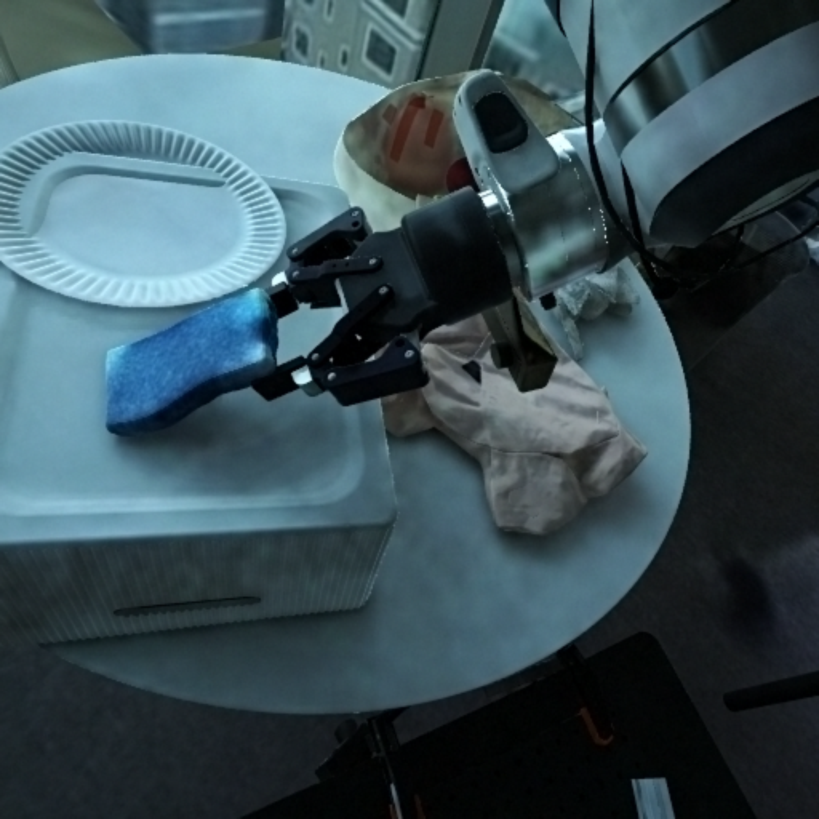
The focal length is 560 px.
Query: Which of the white paper plate located at x=165, y=266 and the blue sponge located at x=144, y=391 is at the greater distance from the camera? Answer in a sentence.
Result: It's the white paper plate.
Query: Sanity check: how long is the blue sponge located at x=144, y=391 really? Roughly is fine. Answer in a sentence.
Result: It comes to about 0.11 m.
